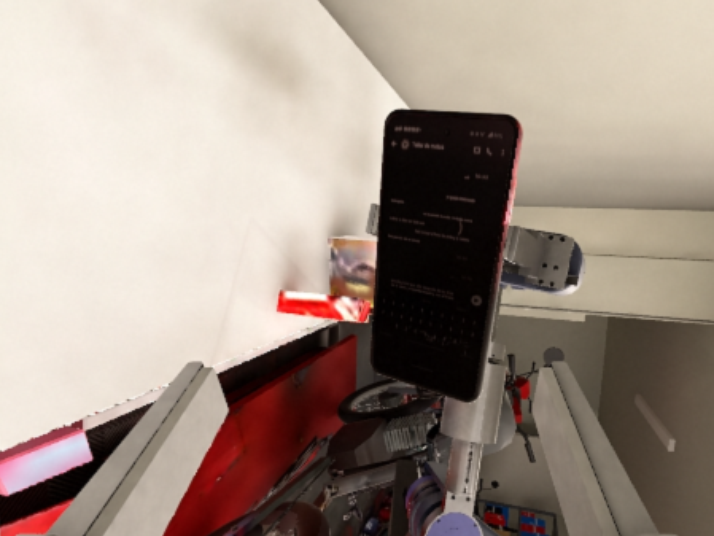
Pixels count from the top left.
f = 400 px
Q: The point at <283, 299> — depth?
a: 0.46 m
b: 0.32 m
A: a
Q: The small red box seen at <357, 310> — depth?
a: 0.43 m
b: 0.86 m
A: a
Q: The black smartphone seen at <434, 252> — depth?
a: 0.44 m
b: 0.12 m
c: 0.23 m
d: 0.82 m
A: c
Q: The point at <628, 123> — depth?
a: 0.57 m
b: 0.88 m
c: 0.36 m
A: b
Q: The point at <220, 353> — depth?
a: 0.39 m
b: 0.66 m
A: a
